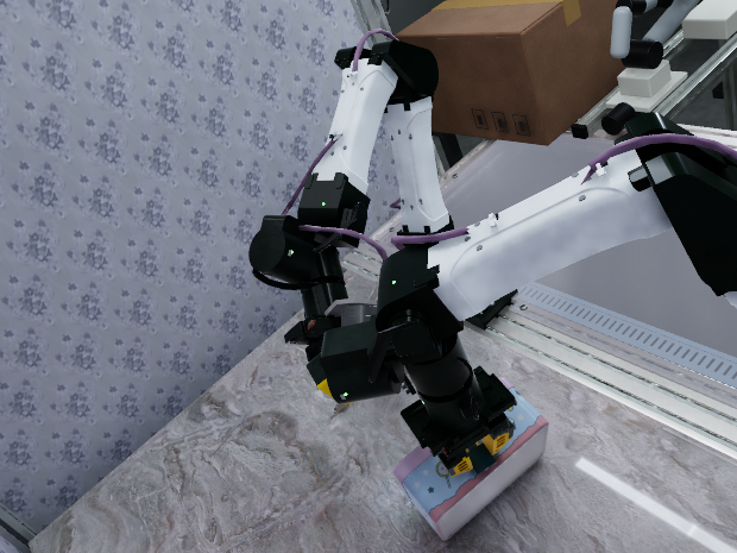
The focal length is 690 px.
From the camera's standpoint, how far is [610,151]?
50.3cm

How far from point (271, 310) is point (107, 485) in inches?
16.44

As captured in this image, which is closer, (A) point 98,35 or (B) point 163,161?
(A) point 98,35

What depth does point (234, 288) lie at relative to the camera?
1.271m

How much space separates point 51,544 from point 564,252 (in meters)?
0.974

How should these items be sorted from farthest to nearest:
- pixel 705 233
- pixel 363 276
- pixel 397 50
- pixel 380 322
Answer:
1. pixel 363 276
2. pixel 397 50
3. pixel 380 322
4. pixel 705 233

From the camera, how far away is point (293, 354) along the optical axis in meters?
1.225

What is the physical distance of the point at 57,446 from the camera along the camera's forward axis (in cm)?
115.5

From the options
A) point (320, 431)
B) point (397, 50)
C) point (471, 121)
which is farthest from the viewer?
point (471, 121)

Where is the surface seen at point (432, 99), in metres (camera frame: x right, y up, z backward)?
(0.093, 0.258, -1.011)

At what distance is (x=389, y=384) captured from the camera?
0.632 meters

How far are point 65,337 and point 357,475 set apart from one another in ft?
1.716

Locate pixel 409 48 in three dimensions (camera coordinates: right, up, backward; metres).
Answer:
(0.055, 0.307, -0.932)

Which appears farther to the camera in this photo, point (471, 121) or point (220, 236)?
point (471, 121)

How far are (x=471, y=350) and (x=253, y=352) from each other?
0.425 metres

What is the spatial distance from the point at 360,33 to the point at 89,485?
3.095 feet

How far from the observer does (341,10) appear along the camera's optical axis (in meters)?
1.238

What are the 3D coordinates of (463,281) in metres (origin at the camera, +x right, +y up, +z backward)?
(0.075, -0.004, -0.550)

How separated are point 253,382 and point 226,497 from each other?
230 mm

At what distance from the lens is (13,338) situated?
106.2 centimetres

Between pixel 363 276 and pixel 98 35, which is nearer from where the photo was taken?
pixel 98 35

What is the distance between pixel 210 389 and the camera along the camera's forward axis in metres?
1.241

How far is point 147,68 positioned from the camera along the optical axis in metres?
1.066
